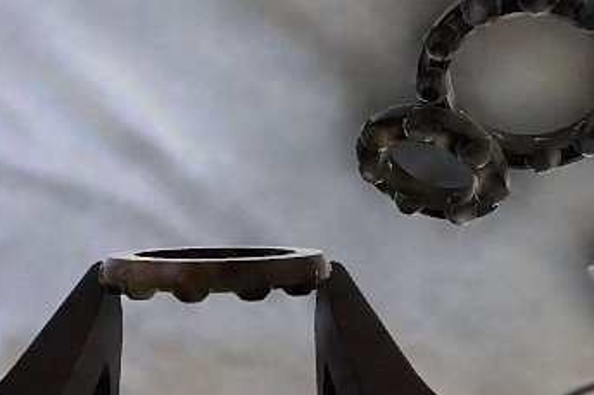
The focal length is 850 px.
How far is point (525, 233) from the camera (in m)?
0.150
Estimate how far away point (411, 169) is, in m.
0.149
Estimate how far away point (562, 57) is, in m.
0.127
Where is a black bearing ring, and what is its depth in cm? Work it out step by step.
Location: (209, 273)
Opposite edges: (98, 275), (329, 275)
Size in the image = 329 - 98 = 231 px
Real size ≈ 3.1 cm
Depth = focal length × real size / size in the image = 850 × 3.1 / 231 = 11.4 cm
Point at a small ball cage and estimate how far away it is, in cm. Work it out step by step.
Location: (427, 128)
Opposite edges: (355, 147), (509, 178)
Size in the image = √((509 - 355)² + (178 - 147)²) = 157 px
Real size ≈ 2.5 cm
Depth = focal length × real size / size in the image = 850 × 2.5 / 157 = 13.5 cm
